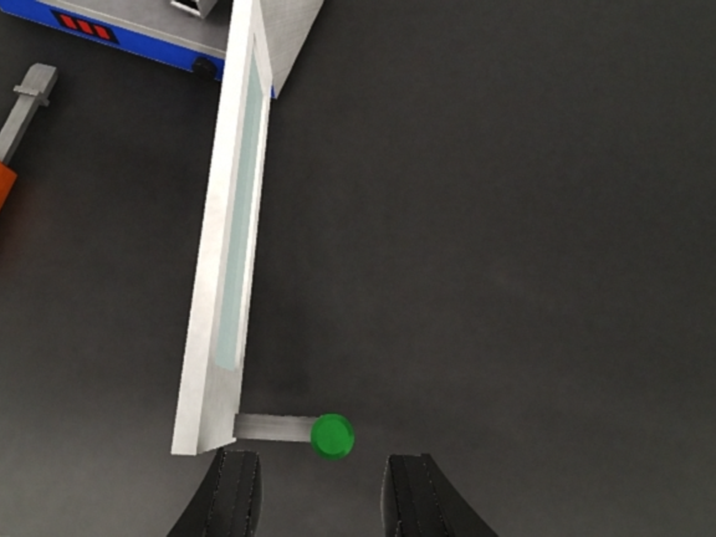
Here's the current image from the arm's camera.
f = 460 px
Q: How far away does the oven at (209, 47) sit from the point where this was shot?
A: 25.9 centimeters or so.
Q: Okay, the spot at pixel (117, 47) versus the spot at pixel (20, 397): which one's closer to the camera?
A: The closer one is the spot at pixel (20, 397).
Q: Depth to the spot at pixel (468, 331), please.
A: About 25.3 centimeters.
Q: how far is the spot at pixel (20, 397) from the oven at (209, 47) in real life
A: 21.7 centimeters or so.
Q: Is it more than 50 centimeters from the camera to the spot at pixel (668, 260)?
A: no
